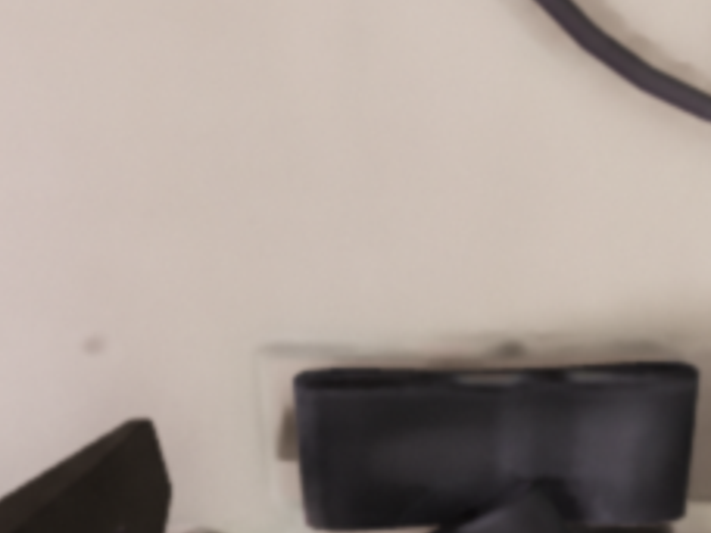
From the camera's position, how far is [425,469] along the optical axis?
0.119 m

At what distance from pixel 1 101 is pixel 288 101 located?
3.9 centimetres

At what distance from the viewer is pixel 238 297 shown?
0.402 ft

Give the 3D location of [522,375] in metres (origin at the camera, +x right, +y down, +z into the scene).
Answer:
(0.024, 0.016, 0.115)

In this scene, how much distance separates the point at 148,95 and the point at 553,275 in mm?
61

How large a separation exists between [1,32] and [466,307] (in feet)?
0.236

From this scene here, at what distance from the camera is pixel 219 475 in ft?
0.428

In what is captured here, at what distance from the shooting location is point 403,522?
0.122m

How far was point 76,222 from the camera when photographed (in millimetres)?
122

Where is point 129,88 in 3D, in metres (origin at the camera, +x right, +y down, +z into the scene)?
(-0.030, -0.023, 0.117)

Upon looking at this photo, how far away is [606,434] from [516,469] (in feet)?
0.047

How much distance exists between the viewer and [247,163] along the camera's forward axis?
11.7 centimetres

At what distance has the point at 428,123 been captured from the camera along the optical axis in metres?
0.113

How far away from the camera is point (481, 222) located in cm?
11.6

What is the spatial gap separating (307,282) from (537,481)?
0.147 feet

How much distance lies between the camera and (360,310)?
4.76 inches

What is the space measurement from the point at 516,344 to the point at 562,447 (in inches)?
0.65

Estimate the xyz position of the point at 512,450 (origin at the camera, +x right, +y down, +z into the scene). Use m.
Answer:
(0.023, 0.027, 0.118)
